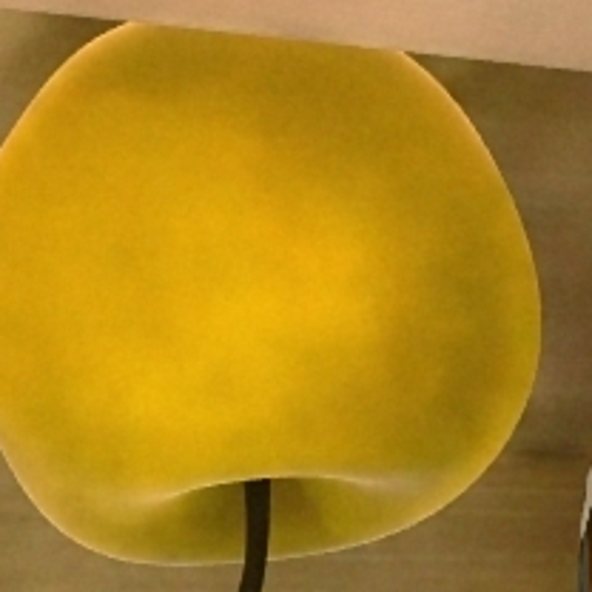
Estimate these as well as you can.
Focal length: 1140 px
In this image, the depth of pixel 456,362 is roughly 5.0in.
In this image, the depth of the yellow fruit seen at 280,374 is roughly 4.7in.
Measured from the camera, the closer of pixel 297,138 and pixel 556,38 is pixel 556,38.
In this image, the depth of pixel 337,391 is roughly 4.8in.
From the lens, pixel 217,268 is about 4.7in away.
